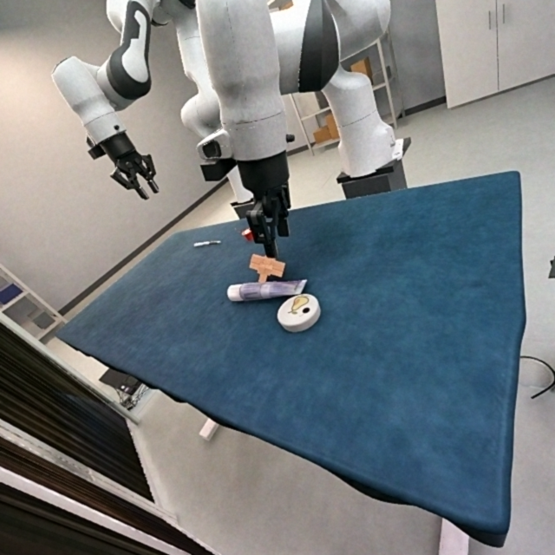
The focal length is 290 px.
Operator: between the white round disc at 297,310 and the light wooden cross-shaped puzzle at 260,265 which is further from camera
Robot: The light wooden cross-shaped puzzle.
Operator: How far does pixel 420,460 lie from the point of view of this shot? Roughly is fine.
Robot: 26 cm.
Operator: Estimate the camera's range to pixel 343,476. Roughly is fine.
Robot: 29 cm.
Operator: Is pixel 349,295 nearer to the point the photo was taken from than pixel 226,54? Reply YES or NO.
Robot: NO.
